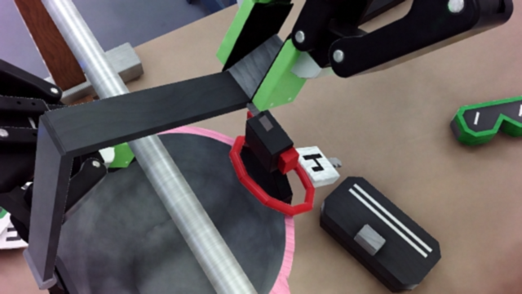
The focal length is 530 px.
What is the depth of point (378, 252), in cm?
46.6
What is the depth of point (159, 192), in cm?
23.5
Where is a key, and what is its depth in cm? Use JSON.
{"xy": [319, 167], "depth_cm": 40.1}
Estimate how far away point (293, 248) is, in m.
0.339
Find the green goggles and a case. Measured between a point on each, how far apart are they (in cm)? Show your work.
Green goggles: at (479, 126), depth ≈ 54.8 cm
Case: at (382, 236), depth ≈ 47.3 cm
Difference in the image plane ≈ 15.6 cm
Depth difference = 54.8 − 47.3 = 7.5 cm
Straight-line distance = √(difference in the image plane² + depth difference²) = √(15.6² + 7.5²) = 17.3 cm
